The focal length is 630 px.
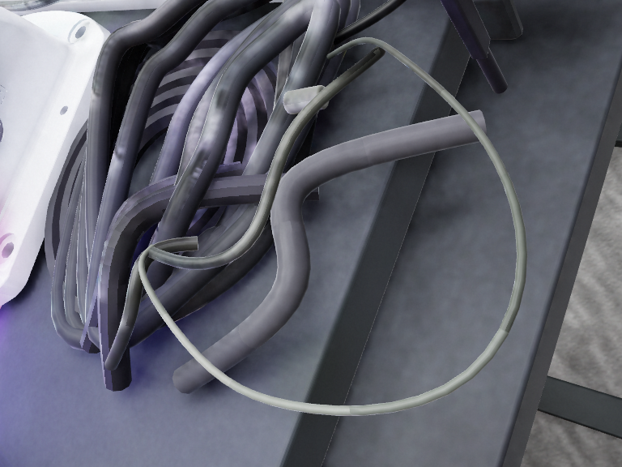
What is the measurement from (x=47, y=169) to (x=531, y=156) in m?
0.231

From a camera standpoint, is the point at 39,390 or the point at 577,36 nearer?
the point at 577,36

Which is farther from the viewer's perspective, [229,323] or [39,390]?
[39,390]

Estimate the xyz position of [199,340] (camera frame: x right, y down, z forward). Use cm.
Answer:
(-4.3, 4.1, 24.1)

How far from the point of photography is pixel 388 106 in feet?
0.785

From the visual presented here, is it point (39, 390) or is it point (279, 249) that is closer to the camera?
point (279, 249)

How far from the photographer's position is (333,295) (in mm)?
218

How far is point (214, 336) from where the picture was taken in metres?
0.238

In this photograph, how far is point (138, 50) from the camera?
31.7cm

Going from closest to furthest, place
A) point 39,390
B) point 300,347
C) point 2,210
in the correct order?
1. point 300,347
2. point 39,390
3. point 2,210

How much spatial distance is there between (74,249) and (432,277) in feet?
0.525

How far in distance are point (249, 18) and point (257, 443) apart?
200 mm

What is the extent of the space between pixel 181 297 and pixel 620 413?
0.939 meters

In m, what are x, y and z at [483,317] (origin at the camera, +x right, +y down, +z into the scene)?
(0.060, 0.029, 0.216)

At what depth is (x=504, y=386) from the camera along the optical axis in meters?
0.203

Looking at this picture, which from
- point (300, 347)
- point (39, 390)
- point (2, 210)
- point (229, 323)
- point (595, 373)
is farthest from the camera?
point (595, 373)

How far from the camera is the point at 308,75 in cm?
22.2

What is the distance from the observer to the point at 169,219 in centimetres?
21.9

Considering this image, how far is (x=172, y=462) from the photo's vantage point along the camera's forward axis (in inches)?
8.86

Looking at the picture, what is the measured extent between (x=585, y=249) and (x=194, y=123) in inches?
40.22

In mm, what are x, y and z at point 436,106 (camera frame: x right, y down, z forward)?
(49, -50, 244)

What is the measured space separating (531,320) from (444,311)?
3.1 cm

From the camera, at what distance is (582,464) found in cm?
97.1
